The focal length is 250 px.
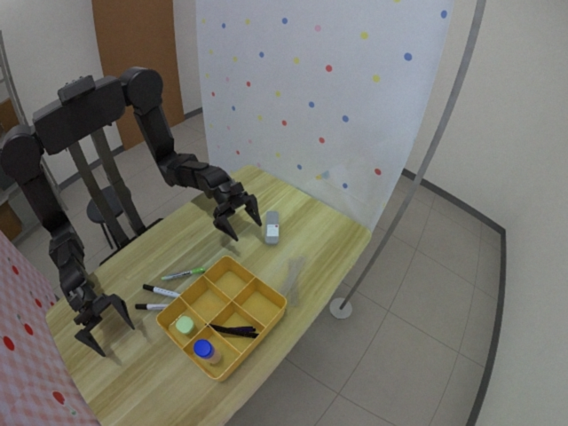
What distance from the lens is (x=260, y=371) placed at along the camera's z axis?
51.8 centimetres

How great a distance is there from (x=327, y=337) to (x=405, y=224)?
1.16m

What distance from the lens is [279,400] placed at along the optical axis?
3.310 feet

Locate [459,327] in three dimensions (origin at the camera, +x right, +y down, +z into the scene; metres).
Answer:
(1.194, 0.777, 1.278)

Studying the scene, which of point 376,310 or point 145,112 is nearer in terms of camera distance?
point 145,112

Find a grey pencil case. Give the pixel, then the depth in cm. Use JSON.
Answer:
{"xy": [270, 229], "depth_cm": 80.6}

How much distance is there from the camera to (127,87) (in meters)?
0.53

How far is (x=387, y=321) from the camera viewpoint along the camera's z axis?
133.3cm

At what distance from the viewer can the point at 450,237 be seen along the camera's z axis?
6.008 ft

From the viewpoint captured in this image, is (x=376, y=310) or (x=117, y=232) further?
(x=376, y=310)

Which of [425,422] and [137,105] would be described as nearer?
[137,105]

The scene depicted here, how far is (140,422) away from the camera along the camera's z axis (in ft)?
1.24

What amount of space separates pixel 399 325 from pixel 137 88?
5.612 feet

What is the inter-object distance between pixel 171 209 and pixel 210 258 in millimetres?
1306

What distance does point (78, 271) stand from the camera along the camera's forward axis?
0.42 metres

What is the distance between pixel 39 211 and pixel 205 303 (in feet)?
1.84

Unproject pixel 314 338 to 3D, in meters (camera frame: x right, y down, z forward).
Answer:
(0.170, 0.699, 1.259)

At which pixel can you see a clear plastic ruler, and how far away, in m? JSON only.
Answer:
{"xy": [293, 278], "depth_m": 0.702}

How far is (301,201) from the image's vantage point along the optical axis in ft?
3.04
